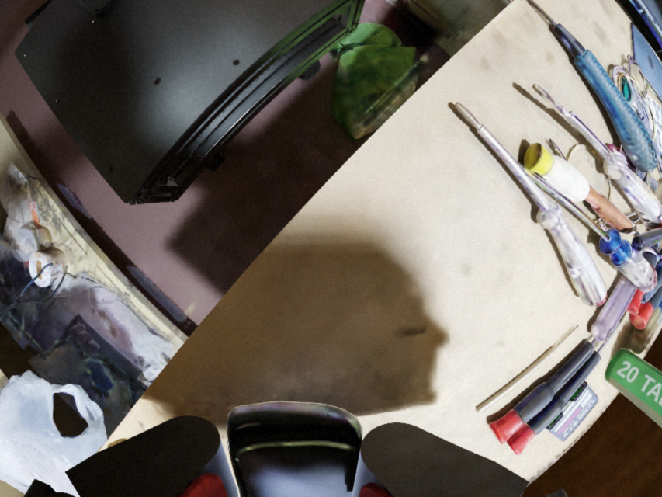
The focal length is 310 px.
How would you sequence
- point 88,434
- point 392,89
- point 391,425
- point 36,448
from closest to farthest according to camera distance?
point 391,425, point 36,448, point 88,434, point 392,89

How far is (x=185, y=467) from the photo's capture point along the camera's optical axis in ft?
0.222

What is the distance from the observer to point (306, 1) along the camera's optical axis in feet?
1.113

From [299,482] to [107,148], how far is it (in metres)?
0.480

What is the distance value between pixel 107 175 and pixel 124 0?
0.319 meters

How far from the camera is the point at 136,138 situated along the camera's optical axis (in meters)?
0.356

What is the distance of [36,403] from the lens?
0.229m

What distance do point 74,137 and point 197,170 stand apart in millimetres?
243

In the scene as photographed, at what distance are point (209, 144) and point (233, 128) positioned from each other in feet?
0.174

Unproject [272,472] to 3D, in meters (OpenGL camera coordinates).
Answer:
(-0.021, -0.084, -0.092)

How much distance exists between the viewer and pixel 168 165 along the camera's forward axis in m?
0.399

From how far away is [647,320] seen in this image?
0.128 metres

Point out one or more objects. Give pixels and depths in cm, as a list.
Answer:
- blue collared screwdriver (633, 261): 10.7 cm
- phone (270, 456): 9.0 cm
- green vitamin tube (632, 373): 12.4 cm
- blue handled screwdriver (618, 111): 10.3 cm

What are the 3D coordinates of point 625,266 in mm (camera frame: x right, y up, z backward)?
(160, -8, -111)

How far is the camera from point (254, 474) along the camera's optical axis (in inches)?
3.60

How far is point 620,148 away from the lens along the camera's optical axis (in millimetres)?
115

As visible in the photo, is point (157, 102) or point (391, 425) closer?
point (391, 425)

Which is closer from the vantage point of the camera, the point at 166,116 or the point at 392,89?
the point at 166,116
